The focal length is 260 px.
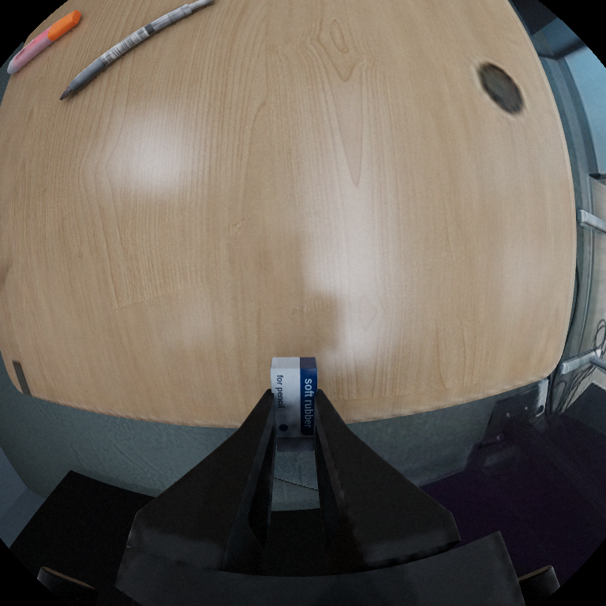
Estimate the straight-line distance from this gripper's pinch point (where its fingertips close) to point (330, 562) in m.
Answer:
0.068

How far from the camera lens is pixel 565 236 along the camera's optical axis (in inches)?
5.54

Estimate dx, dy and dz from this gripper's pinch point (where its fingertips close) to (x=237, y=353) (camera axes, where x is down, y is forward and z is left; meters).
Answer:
(-0.010, 0.048, 0.036)

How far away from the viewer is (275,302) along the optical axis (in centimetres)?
14.8

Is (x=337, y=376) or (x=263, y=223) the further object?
(x=337, y=376)

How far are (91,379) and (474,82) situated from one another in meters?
0.372

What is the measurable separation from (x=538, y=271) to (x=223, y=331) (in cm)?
23.4

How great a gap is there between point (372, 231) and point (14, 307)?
1.041ft

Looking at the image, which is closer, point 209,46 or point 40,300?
point 209,46

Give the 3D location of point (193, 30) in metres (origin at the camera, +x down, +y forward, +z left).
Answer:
(-0.195, 0.104, 0.078)

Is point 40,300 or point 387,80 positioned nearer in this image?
point 387,80

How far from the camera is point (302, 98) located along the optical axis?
0.401 ft

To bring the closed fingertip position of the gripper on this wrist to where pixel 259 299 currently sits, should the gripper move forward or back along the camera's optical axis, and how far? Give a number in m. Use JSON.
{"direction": "forward", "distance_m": 0.041}

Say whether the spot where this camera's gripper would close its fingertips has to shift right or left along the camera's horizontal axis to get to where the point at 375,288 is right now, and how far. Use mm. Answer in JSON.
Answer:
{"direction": "right", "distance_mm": 45}

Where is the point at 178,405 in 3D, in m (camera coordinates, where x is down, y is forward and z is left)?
(0.072, 0.162, 0.087)

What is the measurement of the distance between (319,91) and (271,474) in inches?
7.60

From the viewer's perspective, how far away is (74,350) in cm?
15.3

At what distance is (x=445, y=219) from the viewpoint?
0.139 meters

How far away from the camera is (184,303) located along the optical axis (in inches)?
5.78

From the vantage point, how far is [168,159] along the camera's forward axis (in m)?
0.128

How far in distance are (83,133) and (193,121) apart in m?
0.098

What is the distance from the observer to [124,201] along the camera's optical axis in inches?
5.19

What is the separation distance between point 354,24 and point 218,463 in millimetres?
243

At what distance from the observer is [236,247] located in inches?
5.54

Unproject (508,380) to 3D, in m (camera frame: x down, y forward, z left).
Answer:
(0.064, 0.166, -0.170)
